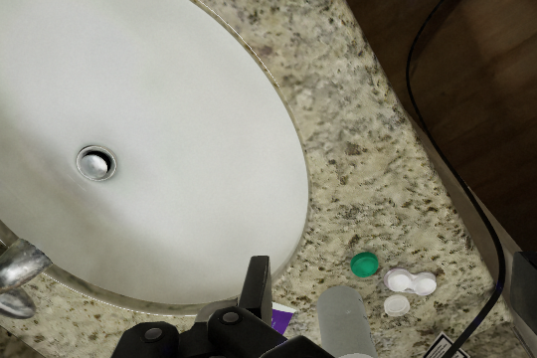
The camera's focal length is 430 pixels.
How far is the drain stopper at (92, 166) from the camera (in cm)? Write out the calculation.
Real size ≈ 3.6 cm
Endpoints: (80, 166), (107, 166)
Apparent size = 107 - 80 = 27 px
Distance from the camera = focal length · real size / apparent size = 430 · 3.6 / 27 = 57.3 cm
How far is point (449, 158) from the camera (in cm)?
138.1
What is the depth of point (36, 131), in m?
0.573
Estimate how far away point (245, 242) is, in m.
0.598
